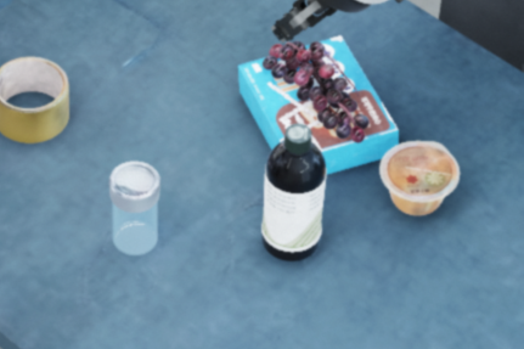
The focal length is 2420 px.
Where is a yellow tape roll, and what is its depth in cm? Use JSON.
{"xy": [49, 72], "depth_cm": 288.0}
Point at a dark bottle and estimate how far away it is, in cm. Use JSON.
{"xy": [291, 172], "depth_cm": 264.2}
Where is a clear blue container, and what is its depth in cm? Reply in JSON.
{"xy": [131, 241], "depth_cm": 272.8}
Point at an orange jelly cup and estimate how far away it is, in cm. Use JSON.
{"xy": [413, 163], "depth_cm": 277.8}
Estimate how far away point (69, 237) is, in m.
2.766
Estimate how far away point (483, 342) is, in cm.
268.1
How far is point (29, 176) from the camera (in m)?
2.825
